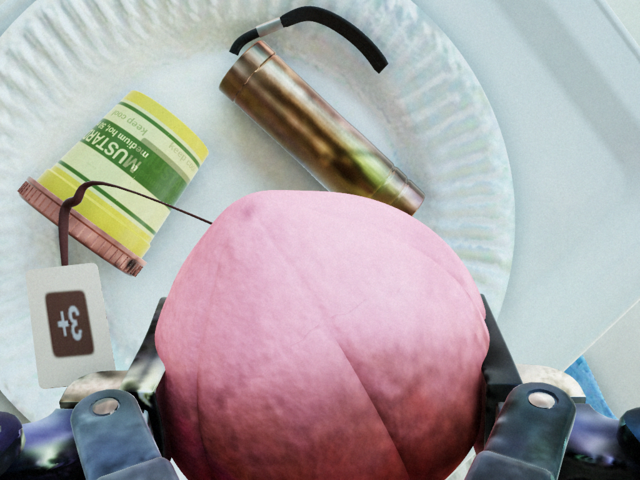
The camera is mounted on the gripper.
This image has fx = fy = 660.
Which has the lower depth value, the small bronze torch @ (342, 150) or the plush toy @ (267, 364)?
the plush toy

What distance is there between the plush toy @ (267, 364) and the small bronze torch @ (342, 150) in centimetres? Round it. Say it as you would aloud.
fifteen centimetres

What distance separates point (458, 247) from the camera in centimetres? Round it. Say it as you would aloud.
twenty-eight centimetres

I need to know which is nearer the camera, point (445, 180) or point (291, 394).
point (291, 394)

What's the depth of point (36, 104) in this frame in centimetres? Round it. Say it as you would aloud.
twenty-five centimetres

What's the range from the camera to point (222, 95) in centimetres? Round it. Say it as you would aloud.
twenty-seven centimetres

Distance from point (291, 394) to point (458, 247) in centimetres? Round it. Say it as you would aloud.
seventeen centimetres

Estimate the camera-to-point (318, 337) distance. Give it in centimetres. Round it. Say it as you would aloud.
twelve centimetres

